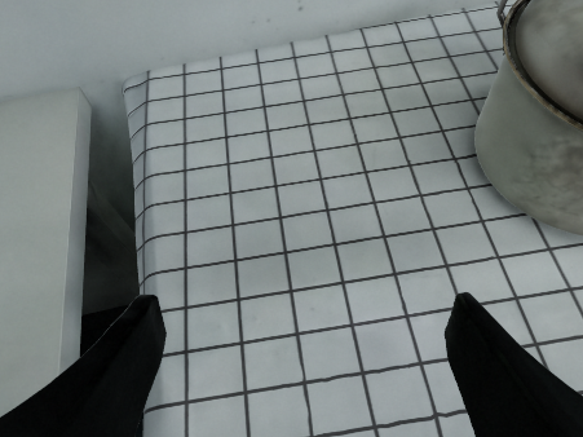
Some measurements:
distance camera the silver pot at x=561, y=179
Reply in plain English.
=> Its depth is about 0.333m.
Along the viewing direction, how far away is the spot at x=193, y=387? Reply in plain English.
=> About 0.338m.
Distance of the spot at x=151, y=1 from the lens? Reply in plain English.
=> Roughly 0.477m from the viewpoint.
Who's closer to the camera, the spot at x=506, y=198 or the spot at x=358, y=407? Reply in plain English.
=> The nearer one is the spot at x=358, y=407.
What distance is the spot at x=369, y=351 from the camera at? Reply in plain English.
=> 0.341m.
If you measured straight from the silver pot at x=561, y=179 to the spot at x=572, y=308 with a ruler, what would you get? Reply in plain English.
=> 0.109m or so.
What's the range from the camera to the spot at x=572, y=308? Reply in plain English.
=> Approximately 0.344m.
